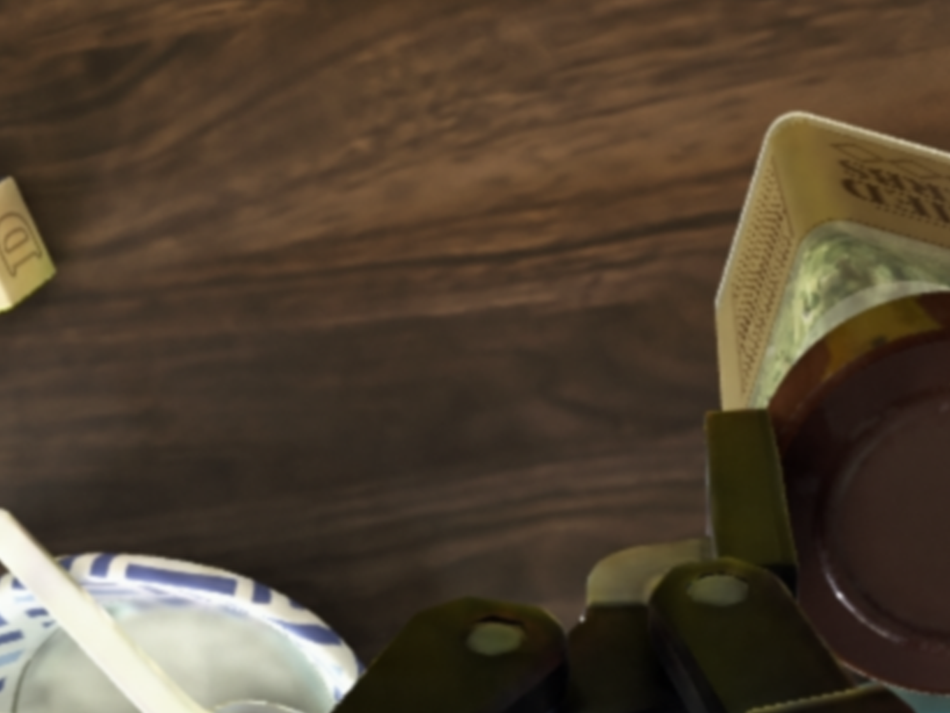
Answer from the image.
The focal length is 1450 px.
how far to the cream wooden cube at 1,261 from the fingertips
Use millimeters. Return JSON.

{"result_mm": 286}

